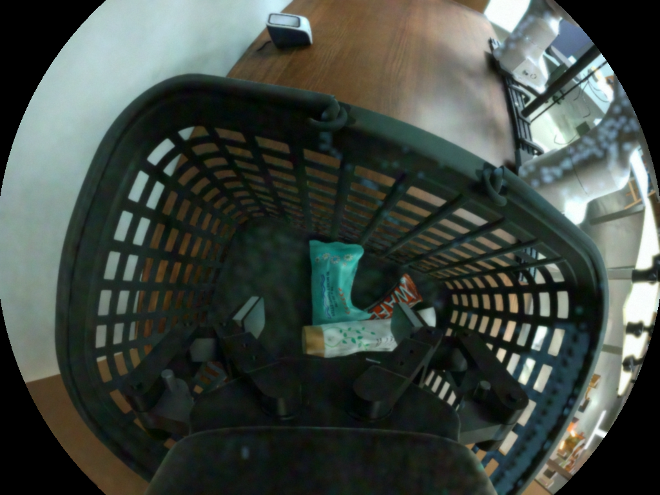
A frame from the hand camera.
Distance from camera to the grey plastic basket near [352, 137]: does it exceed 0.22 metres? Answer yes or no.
No.
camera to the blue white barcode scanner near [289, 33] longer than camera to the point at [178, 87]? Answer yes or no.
Yes.
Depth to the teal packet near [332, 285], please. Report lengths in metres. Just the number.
0.285
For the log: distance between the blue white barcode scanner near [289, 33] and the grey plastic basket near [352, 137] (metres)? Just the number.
0.539
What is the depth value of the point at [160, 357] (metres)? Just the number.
0.064
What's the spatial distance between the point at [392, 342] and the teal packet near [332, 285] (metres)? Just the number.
0.113
